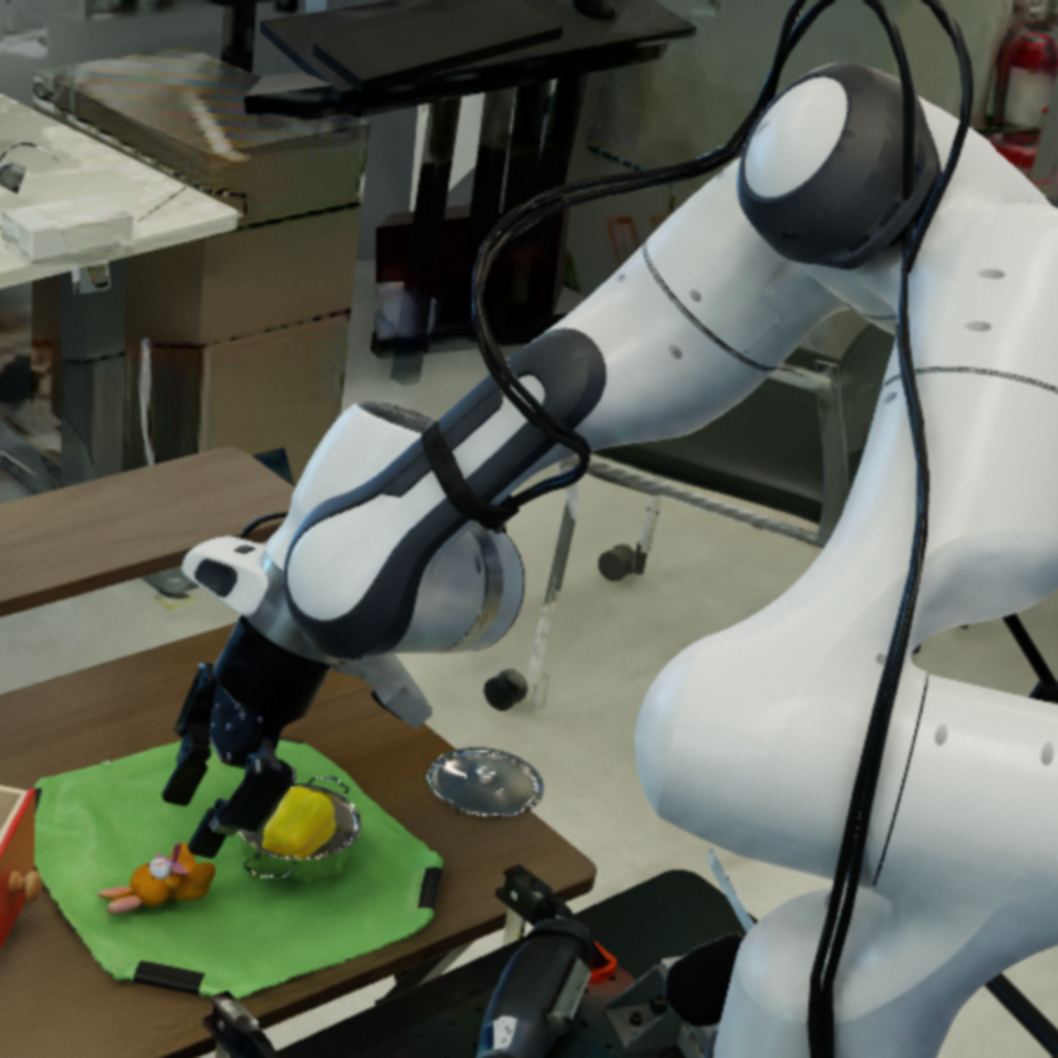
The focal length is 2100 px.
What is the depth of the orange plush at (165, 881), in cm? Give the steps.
Actual size: about 8.1 cm
Edges: (107, 911), (205, 862)
Size in pixels = sqrt((205 - 107)^2 + (911 - 862)^2) = 110 px
Distance = focal length * actual size / size in pixels = 2100 * 8.1 / 110 = 154.6 cm
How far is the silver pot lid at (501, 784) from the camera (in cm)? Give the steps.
Actual size: about 9.7 cm
Edges: (428, 770), (544, 793)
Size in pixels = sqrt((544 - 428)^2 + (793 - 770)^2) = 118 px
Distance = focal length * actual size / size in pixels = 2100 * 9.7 / 118 = 172.6 cm
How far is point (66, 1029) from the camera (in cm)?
147.5
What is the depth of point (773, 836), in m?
1.001
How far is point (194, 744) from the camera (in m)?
1.559
